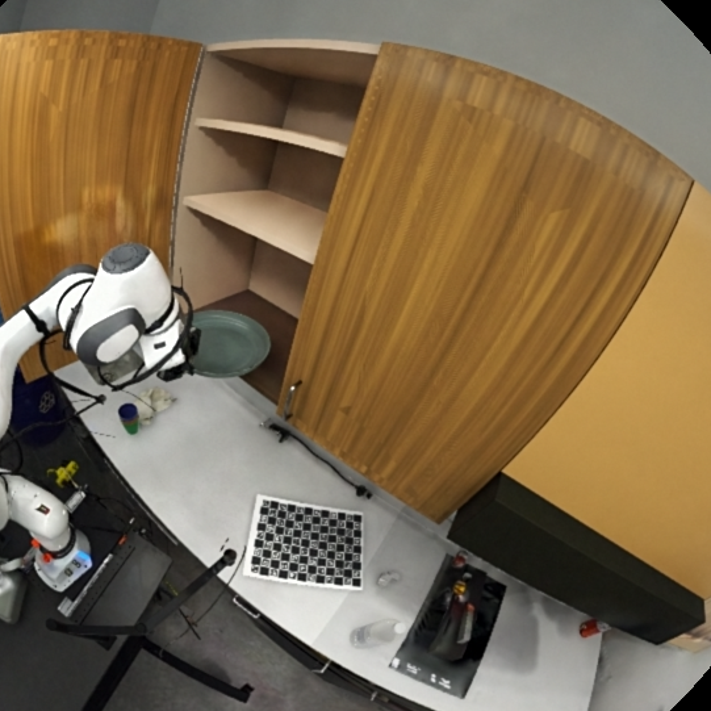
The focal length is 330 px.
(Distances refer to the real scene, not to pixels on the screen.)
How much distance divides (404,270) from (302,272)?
0.576m

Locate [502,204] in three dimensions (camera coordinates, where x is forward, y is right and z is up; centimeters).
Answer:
(36.8, 18.9, 19.0)

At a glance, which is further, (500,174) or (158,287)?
(158,287)

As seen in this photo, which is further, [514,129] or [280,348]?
[280,348]

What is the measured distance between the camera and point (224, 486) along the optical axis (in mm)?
1045

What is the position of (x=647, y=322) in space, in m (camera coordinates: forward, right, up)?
(0.322, 0.385, 0.044)

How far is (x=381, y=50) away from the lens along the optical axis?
13.16 inches

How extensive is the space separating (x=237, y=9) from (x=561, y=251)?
127.8 cm

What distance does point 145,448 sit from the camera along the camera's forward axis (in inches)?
40.57

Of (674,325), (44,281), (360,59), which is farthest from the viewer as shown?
(44,281)

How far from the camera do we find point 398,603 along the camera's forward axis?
2.929ft

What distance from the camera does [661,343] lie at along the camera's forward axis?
12.54 inches

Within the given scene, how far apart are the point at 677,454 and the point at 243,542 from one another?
1.132 metres

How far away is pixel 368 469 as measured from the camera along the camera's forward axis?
2.229 feet

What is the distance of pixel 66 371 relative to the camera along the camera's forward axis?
1115 millimetres

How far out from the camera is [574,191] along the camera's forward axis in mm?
314

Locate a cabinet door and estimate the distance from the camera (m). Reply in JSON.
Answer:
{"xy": [515, 234], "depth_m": 0.376}

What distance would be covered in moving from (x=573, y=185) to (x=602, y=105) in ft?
1.445

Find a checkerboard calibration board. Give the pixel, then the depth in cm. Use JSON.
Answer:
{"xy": [329, 535], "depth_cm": 101.7}
